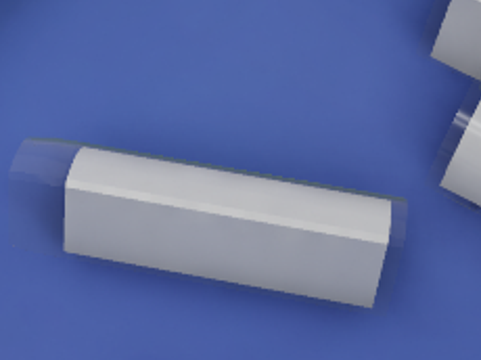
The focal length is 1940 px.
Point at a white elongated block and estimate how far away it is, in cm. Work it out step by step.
Pixel: (262, 222)
Opposite edges: (8, 187), (401, 258)
Span in the image = sqrt((401 - 8)**2 + (258 - 187)**2) = 399 px
Real span ~ 6.5 cm
Depth = focal length * real span / span in the image = 1940 * 6.5 / 399 = 31.6 cm
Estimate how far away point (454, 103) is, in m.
0.342
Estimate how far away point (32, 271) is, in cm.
33.6
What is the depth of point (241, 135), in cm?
34.3
